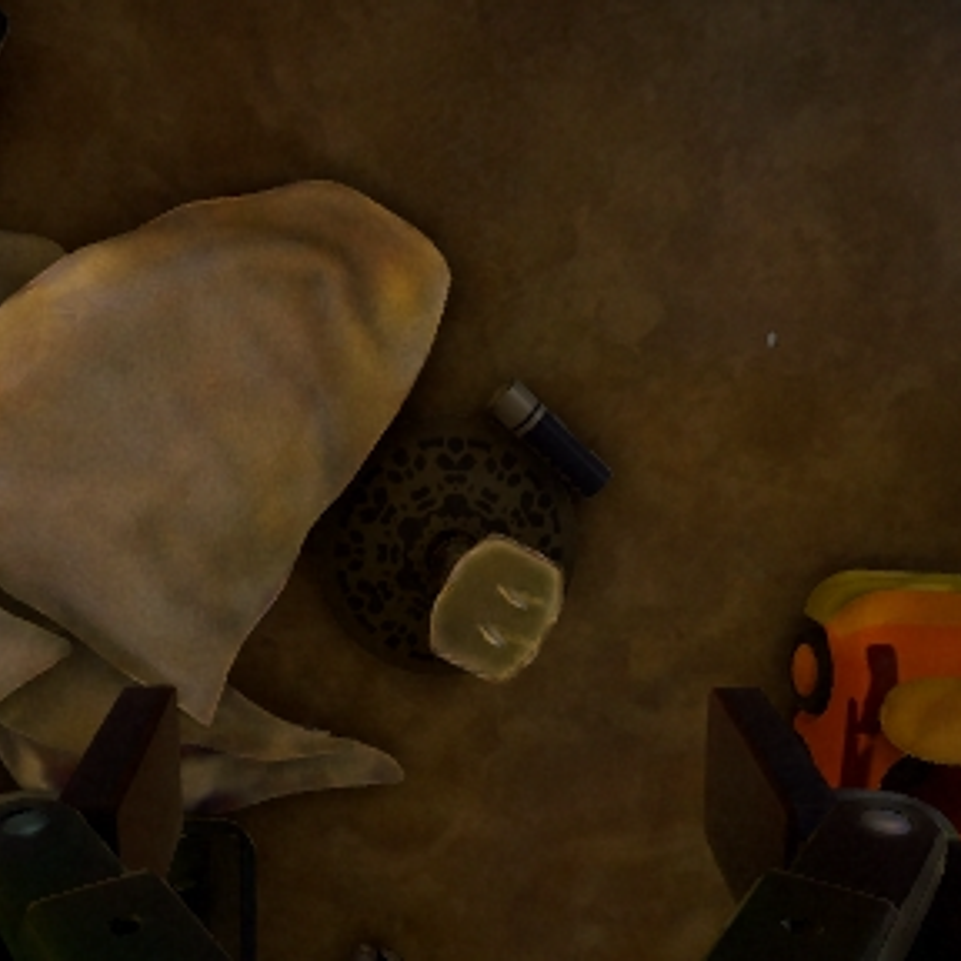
Along the approach axis only, how far from the fingertips to the pale yellow octagonal plug near <508, 622>? (in centimetres) Number only.
=> 19.3
How long is a straight line from the fingertips to pixel <545, 362>? (in centimetres) Number only.
=> 29.4
Please report the left/right offset of the white cloth near <245, 418> from the gripper. (in centimetres) Number only. Positive means left.
=> 5.7
Please give the three-axis offset from the jaws to pixel <388, 322>. (in centimetres) Number only. Count left and up and forward as positive.
=> 1.2, 2.9, 27.4
How far is it, along the gripper's heading, from the fingertips to the battery near <578, 472>? (in centimetres) Number only.
=> 27.5
